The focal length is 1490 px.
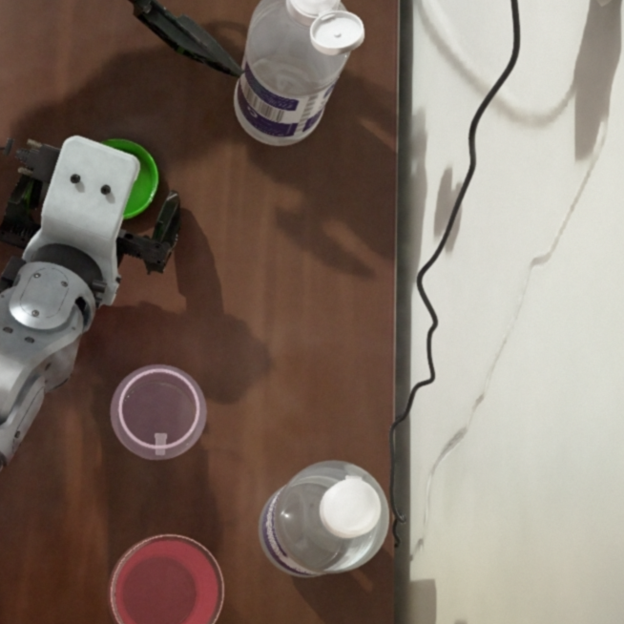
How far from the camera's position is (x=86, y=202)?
3.051 feet

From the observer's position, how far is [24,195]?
986 mm

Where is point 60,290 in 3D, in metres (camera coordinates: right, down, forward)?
(-0.154, -0.013, 0.908)

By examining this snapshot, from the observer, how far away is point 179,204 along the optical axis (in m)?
1.035

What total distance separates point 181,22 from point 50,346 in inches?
8.63

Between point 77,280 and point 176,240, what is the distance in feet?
0.397

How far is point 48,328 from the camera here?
88.8cm

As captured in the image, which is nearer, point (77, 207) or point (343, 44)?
point (343, 44)

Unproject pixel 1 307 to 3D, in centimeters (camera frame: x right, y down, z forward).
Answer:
(-18.7, -0.3, 89.4)

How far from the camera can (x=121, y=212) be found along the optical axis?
931 mm

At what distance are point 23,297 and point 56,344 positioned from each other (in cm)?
3.7

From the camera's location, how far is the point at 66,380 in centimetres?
92.6

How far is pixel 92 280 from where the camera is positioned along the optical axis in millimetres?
946

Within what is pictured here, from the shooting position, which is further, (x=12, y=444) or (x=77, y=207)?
(x=77, y=207)

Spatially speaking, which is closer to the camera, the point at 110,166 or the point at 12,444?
the point at 12,444

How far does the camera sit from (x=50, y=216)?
93.4cm

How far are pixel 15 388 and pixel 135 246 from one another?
0.165 metres
